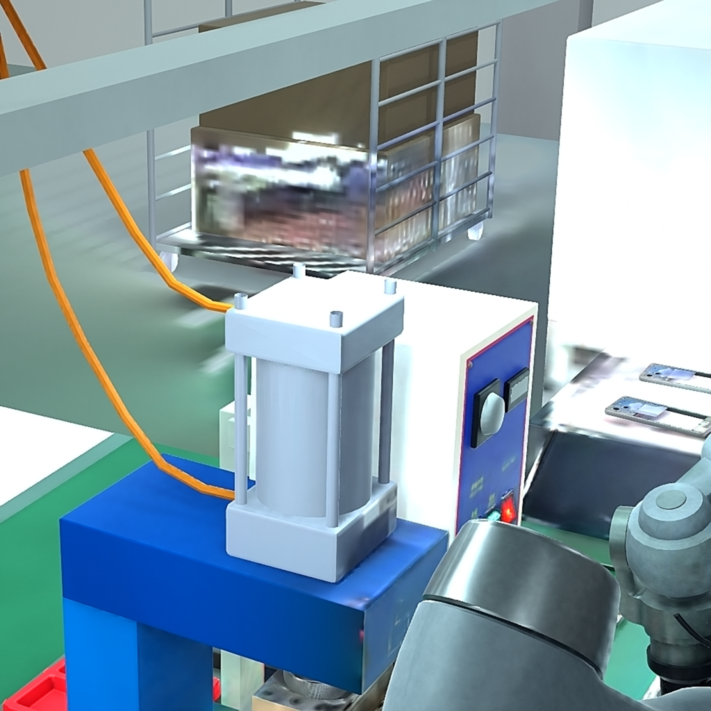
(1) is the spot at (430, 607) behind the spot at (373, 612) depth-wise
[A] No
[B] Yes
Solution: A
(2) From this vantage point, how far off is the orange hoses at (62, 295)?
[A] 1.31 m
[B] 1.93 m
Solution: A
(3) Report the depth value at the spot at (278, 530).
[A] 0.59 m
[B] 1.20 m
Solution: B
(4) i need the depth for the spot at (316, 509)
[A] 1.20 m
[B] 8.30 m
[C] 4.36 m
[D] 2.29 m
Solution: A
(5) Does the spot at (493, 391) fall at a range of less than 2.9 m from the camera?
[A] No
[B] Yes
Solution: B
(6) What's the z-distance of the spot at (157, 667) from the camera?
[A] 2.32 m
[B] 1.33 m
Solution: B
